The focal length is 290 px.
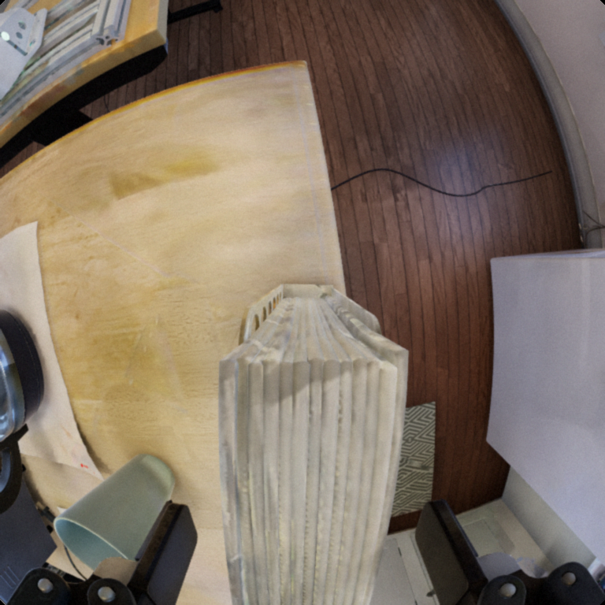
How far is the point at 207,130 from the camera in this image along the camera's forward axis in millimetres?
213

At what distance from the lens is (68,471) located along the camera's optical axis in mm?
258

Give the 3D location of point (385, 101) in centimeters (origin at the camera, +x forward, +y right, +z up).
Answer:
(99.9, 35.1, 85.1)

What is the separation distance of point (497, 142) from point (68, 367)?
1.613m

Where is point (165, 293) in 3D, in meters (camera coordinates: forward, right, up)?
(0.230, -0.117, 0.008)

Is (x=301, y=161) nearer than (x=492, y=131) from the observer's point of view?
Yes

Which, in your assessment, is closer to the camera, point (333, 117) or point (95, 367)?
point (95, 367)

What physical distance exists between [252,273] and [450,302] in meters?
1.082

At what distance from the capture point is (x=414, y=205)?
1.053 meters

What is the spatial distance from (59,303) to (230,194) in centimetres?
21.5

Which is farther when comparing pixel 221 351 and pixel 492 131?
pixel 492 131

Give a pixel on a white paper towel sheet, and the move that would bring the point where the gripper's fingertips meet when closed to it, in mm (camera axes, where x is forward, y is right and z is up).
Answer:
(48, 441), offset (162, -336, -109)

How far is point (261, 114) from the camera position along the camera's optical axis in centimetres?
21.1

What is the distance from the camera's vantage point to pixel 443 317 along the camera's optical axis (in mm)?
1103

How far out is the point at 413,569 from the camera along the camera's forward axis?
0.898 metres

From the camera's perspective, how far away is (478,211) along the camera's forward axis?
1050 mm

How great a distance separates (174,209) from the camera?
0.726ft

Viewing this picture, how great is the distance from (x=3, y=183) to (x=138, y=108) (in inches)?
9.21
